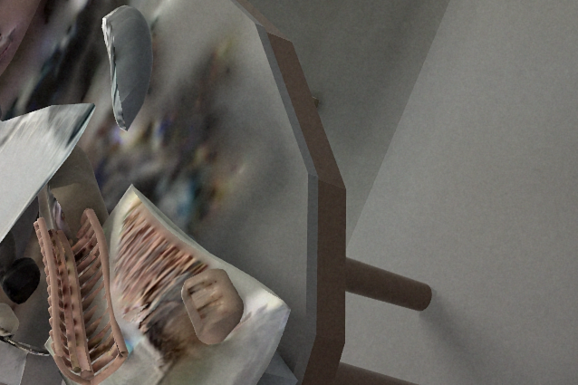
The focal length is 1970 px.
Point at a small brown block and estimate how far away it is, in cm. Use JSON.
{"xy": [213, 323], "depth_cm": 126.8}
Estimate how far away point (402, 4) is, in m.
2.479
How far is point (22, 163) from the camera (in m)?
1.456
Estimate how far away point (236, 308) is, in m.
1.267
